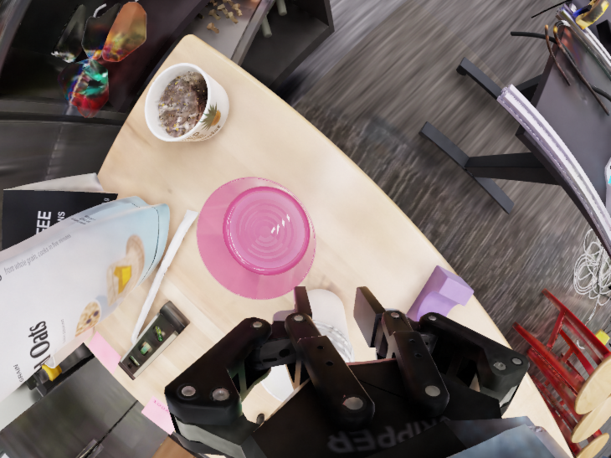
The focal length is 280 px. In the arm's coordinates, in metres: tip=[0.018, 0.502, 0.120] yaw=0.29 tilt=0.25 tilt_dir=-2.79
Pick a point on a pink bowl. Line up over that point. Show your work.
Pink bowl: pixel (251, 231)
Spot straight below the gripper: (337, 246)
Error right in the image ≈ -0.093 m
Error up in the image ≈ 0.009 m
Image right, in the arm's axes = (cos(yaw), sin(yaw)) = (cos(0.29), sin(0.29)) = (0.958, 0.286)
Image up, in the arm's axes = (-sin(yaw), cos(yaw)) = (-0.286, 0.958)
Move = error right * image right + error up * image up = -0.093 * (0.958, 0.286) + 0.009 * (-0.286, 0.958) = (-0.092, -0.018) m
New position = tip + move = (0.018, 0.502) + (-0.092, -0.018) = (-0.074, 0.484) m
Length of the move = sqrt((-0.092)^2 + (-0.018)^2) = 0.094 m
Lined up to begin with (within 0.02 m)? 0.094 >= 0.02, so no
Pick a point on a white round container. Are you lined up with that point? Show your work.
White round container: pixel (209, 115)
Spot straight below the gripper: (337, 246)
Error right in the image ≈ -0.123 m
Error up in the image ≈ 0.130 m
Image right, in the arm's axes = (cos(yaw), sin(yaw)) = (cos(0.29), sin(0.29)) = (0.958, 0.286)
Image up, in the arm's axes = (-sin(yaw), cos(yaw)) = (-0.286, 0.958)
Move = error right * image right + error up * image up = -0.123 * (0.958, 0.286) + 0.130 * (-0.286, 0.958) = (-0.155, 0.089) m
New position = tip + move = (0.018, 0.502) + (-0.155, 0.089) = (-0.137, 0.591) m
Length of the move = sqrt((-0.155)^2 + 0.089^2) = 0.179 m
Lined up (within 0.02 m)? 0.179 >= 0.02, so no
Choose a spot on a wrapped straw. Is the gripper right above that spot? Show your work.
Wrapped straw: pixel (166, 262)
Spot straight below the gripper: (337, 246)
Error right in the image ≈ -0.208 m
Error up in the image ≈ -0.037 m
Image right, in the arm's axes = (cos(yaw), sin(yaw)) = (cos(0.29), sin(0.29)) = (0.958, 0.286)
Image up, in the arm's axes = (-sin(yaw), cos(yaw)) = (-0.286, 0.958)
Move = error right * image right + error up * image up = -0.208 * (0.958, 0.286) + (-0.037) * (-0.286, 0.958) = (-0.189, -0.095) m
New position = tip + move = (0.018, 0.502) + (-0.189, -0.095) = (-0.171, 0.407) m
Length of the move = sqrt((-0.189)^2 + (-0.095)^2) = 0.212 m
Lined up (within 0.02 m)? 0.212 >= 0.02, so no
